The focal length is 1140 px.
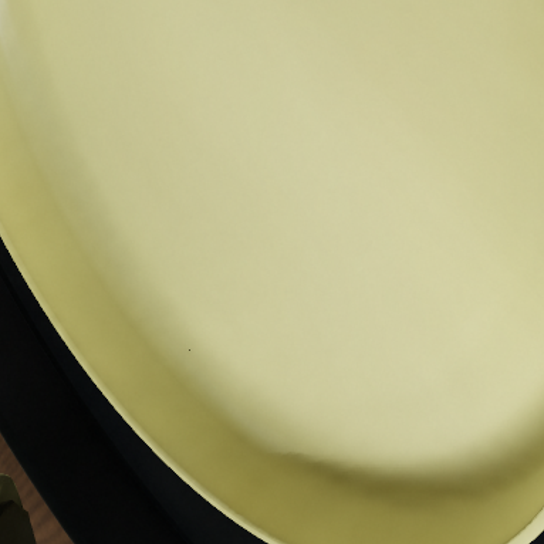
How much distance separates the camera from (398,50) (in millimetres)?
167

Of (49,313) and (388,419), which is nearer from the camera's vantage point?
(388,419)

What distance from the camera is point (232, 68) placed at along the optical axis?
0.202 meters

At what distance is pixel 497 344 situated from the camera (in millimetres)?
178

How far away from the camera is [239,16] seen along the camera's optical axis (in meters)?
0.194

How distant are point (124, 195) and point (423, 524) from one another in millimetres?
101

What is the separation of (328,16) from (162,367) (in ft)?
0.362

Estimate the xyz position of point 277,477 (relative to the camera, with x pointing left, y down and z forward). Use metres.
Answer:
(-0.001, 0.043, 0.237)

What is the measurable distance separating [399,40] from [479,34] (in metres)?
0.016

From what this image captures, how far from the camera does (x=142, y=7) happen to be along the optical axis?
0.216 meters

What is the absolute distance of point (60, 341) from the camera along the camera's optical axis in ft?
1.090

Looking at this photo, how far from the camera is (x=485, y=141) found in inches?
6.36

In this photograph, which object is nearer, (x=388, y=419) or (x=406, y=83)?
(x=406, y=83)

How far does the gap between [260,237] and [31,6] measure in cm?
8.0

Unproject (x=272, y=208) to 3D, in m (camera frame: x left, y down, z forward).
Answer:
(0.000, -0.012, 0.211)

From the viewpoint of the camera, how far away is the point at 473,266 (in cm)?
17.4
